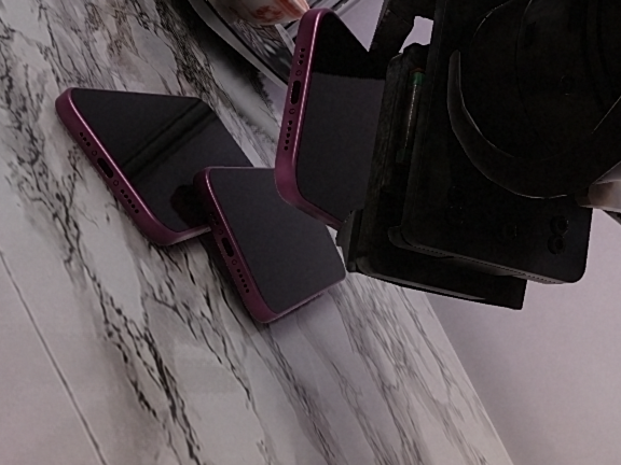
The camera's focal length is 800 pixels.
From the viewpoint of this photo, the spot at pixel (529, 80) is 19.6 cm away.
Of the pair the spot at pixel (23, 120) and the spot at pixel (404, 406), the one farther out is the spot at pixel (404, 406).
The spot at pixel (249, 97) lies at roughly 59.6 cm from the camera.
The depth at the spot at pixel (163, 225) is 30.0 cm.
The distance separating the spot at pixel (404, 406) and the spot at pixel (163, 225) is roughly 20.5 cm.
